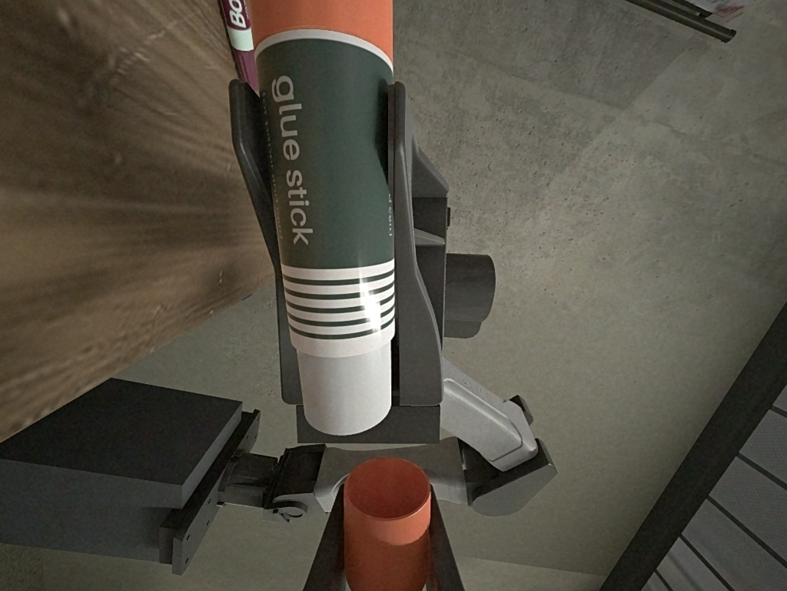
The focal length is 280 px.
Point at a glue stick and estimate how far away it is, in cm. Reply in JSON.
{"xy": [316, 68], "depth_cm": 4.5}
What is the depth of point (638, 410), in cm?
101.8
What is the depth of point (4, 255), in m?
0.11
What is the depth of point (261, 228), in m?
0.07
